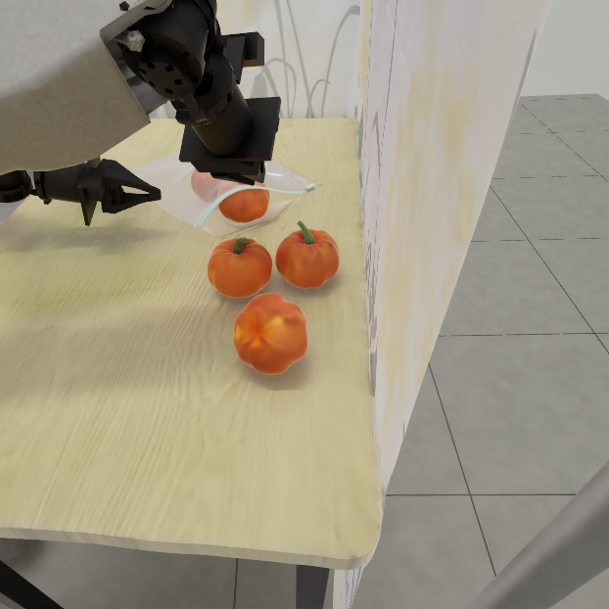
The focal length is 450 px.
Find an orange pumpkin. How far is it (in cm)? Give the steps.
Position in the image: (272, 345)
Edge pixels: (270, 292), (270, 374)
Size in pixels = 374 - 292 = 82 px
Actual size ~ 8.5 cm
Distance from the camera = focal length * actual size / size in pixels = 450 * 8.5 / 82 = 46.6 cm
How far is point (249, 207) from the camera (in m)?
0.68
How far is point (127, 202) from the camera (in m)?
0.66
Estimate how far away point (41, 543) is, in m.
1.12
